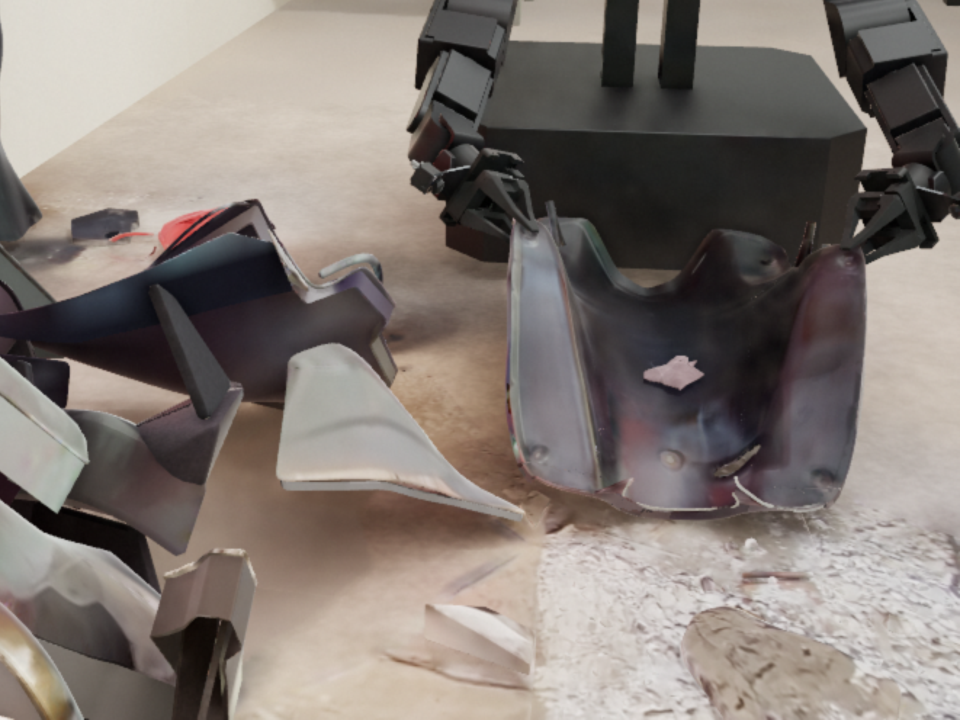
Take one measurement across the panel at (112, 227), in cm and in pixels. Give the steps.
Real size ≈ 11.0 cm
Endpoints: (71, 227), (139, 227)
Apparent size = 139 - 71 = 68 px
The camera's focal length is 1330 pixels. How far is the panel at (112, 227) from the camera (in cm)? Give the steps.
Distance from the camera = focal length × real size / apparent size = 1330 × 11.0 / 68 = 215.1 cm
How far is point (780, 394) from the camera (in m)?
1.416
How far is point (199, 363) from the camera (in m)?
1.183
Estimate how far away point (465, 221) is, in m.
1.515
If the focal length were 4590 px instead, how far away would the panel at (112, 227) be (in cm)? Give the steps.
Distance from the camera = focal length × real size / apparent size = 4590 × 11.0 / 68 = 742.5 cm
